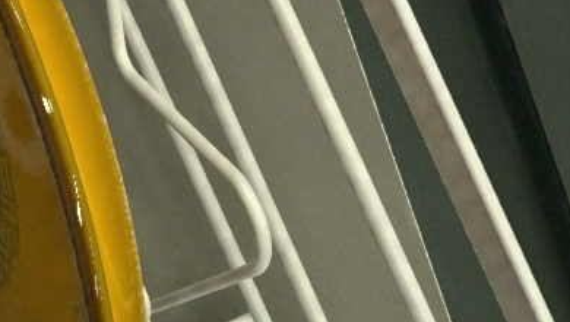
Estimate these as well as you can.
Depth reading at the spot at pixel (196, 236), in mm? Leave out the unit.
=> 266
which is nearer, the spot at pixel (358, 94) or the white wire dish rack seen at (190, 37)
=> white wire dish rack seen at (190, 37)
What's the distance to the spot at pixel (141, 79) from the camera position, in mm? Leave out the unit.
=> 195
Give me the depth of the spot at pixel (48, 176). Report lengths in mm. Leave out the unit.
=> 156
Estimate how far from the lens the spot at pixel (219, 313) is. Report lengths in mm. Leave out the unit.
=> 264
Please report the distance between the lens and the spot at pixel (73, 0). Report lengths in mm. Leave out the unit.
=> 266
Give the depth of the spot at pixel (383, 277) relative to the camera. Report lengths in mm. Leave out the unit.
=> 275
